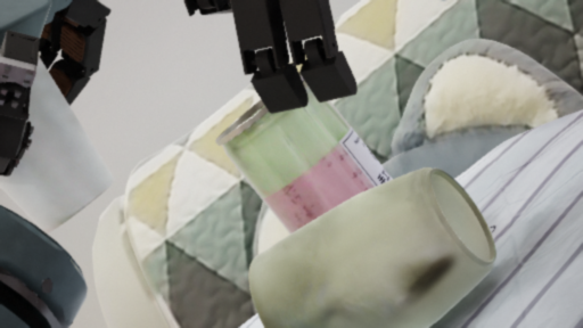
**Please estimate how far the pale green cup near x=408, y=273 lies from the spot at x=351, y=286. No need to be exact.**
3 cm

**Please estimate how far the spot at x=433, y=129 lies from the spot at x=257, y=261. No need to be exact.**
83 cm

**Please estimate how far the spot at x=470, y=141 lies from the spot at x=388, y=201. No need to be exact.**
83 cm

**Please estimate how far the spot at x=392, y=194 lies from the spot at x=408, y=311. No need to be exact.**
6 cm

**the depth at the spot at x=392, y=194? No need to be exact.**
79 cm

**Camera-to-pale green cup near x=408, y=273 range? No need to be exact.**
78 cm

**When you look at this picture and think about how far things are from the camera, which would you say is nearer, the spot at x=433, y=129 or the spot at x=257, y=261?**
The spot at x=257, y=261

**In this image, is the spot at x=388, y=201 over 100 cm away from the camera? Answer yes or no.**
No

